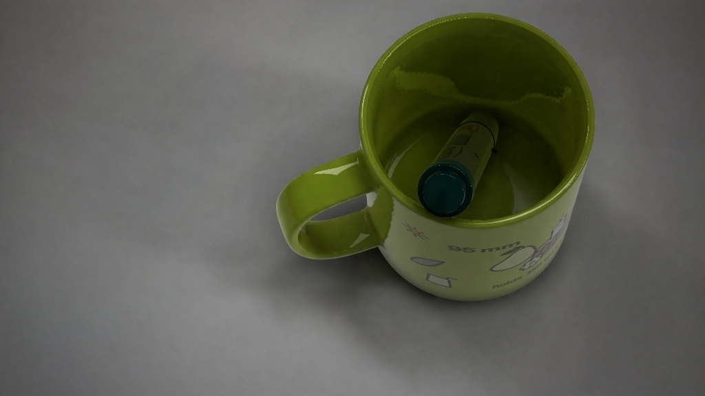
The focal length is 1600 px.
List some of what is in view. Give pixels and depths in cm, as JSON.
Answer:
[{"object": "marker", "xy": [461, 175], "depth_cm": 55.9}, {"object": "green cup", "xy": [546, 183], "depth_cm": 66.5}]

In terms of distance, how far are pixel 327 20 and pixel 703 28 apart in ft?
0.537

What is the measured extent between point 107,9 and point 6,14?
45mm

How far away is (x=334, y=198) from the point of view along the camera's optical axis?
59.0 cm

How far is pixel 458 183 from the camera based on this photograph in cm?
55.6

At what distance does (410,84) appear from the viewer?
63.1cm

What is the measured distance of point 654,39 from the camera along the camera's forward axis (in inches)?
27.37

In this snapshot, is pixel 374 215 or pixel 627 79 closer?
pixel 374 215

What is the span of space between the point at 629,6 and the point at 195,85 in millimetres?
193

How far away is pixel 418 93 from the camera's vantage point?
64.6cm

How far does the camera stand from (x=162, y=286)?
2.182 ft

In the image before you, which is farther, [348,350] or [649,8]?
[649,8]

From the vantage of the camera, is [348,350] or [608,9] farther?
[608,9]

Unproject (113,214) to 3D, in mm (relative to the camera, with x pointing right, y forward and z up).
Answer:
(-101, 677, -7)

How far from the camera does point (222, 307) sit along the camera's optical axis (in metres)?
0.661

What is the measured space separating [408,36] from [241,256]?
130 mm

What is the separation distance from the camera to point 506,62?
62.4 centimetres

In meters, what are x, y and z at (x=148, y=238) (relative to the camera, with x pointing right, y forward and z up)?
(-0.086, 0.672, -0.017)
